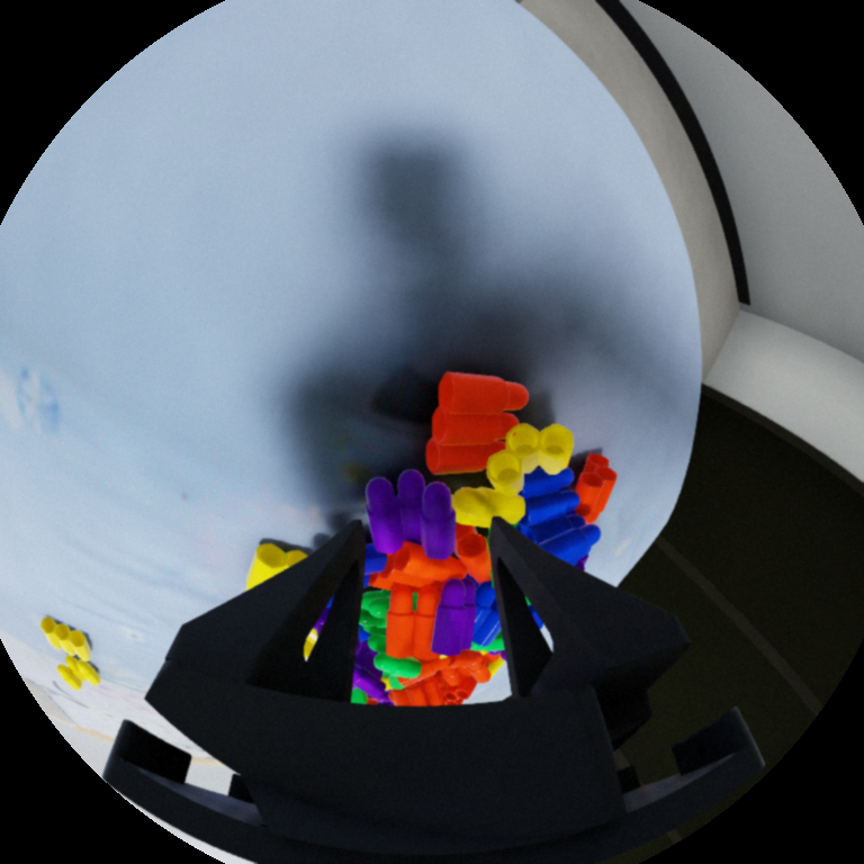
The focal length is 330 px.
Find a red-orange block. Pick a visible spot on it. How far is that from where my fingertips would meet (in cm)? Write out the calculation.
Where the fingertips would meet: at (427, 532), depth ≈ 11.5 cm
Red-orange block: at (461, 398), depth ≈ 11.8 cm
Forward = object depth − fingertip depth = 11.8 − 11.5 = 0.3 cm
Right of the fingertips ≈ 1.2 cm
Down from the fingertips ≈ -4.8 cm
Distance = √(forward² + right² + down²) = √(0.3² + 1.2² + (-4.8)²) = 5.0 cm
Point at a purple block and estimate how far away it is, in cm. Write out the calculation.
Position in the image: (396, 519)
Edge pixels: (366, 514), (455, 514)
Span in pixels = 455 − 366 = 89 px
True span ≈ 3.7 cm
Distance = focal length × true span ÷ span in pixels = 330 × 3.7 ÷ 89 = 13.7 cm
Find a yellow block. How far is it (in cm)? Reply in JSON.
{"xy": [527, 458], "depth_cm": 13.3}
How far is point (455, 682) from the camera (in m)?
0.24
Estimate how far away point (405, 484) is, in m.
0.13
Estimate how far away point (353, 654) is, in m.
0.09
